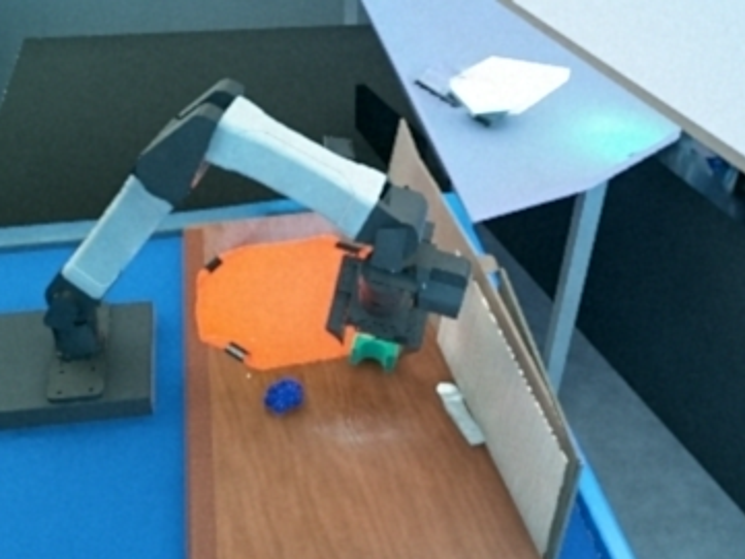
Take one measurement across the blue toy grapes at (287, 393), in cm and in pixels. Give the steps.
Actual size ~ 5.5 cm
Opposite edges: (266, 404), (302, 386)
Size in the image = sqrt((302 - 266)**2 + (404 - 386)**2) = 40 px
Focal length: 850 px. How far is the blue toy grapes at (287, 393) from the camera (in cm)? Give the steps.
Distance = focal length * actual size / size in the image = 850 * 5.5 / 40 = 116.9 cm
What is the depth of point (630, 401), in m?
2.20
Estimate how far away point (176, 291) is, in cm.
134.2
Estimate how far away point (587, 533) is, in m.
1.00
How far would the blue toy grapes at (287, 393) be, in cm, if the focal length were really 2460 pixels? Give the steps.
Distance = focal length * actual size / size in the image = 2460 * 5.5 / 40 = 338.2 cm
